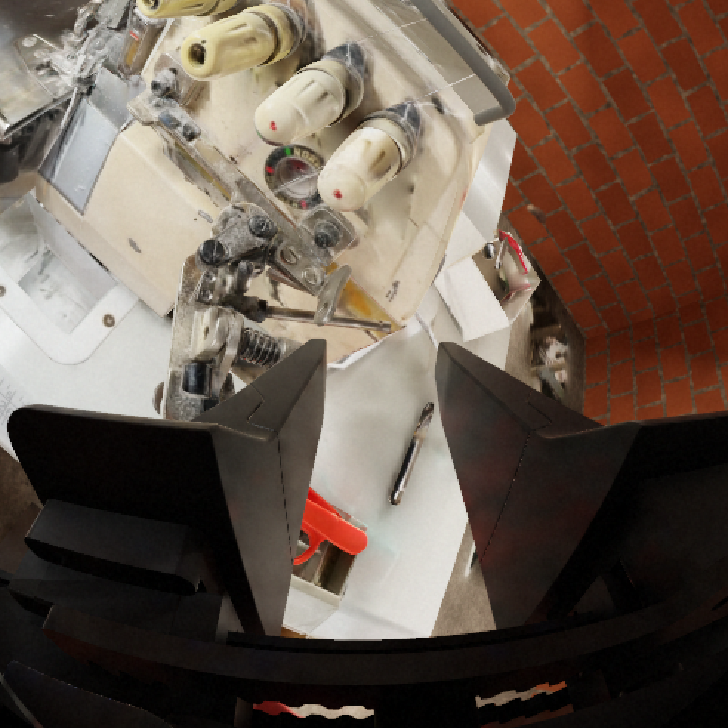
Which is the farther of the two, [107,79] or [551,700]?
[107,79]

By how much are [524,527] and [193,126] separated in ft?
0.546

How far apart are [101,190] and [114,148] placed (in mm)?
27

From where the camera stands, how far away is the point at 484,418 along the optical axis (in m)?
0.080

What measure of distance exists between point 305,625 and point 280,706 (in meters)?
0.170

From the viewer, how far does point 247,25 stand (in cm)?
9.1

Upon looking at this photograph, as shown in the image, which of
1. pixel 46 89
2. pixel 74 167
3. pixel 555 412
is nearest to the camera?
pixel 555 412

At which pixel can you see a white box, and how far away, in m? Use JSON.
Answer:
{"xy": [469, 293], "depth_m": 0.420}

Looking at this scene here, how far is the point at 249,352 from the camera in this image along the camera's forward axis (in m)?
0.136

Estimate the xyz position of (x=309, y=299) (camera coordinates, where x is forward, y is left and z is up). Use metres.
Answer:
(0.213, 0.028, 0.033)

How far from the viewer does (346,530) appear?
27.1cm

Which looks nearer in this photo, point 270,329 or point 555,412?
point 555,412

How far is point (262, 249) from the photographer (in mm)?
144

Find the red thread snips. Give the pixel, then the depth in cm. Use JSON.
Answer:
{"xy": [317, 515], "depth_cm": 26.2}

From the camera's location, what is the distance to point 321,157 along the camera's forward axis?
150mm

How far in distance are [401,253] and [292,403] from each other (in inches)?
4.68

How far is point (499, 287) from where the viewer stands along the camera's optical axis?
49.6cm

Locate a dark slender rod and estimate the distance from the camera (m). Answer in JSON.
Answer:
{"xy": [423, 422], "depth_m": 0.365}

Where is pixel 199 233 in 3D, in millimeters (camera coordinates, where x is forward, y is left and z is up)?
(176, 75, 58)

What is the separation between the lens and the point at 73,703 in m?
0.014
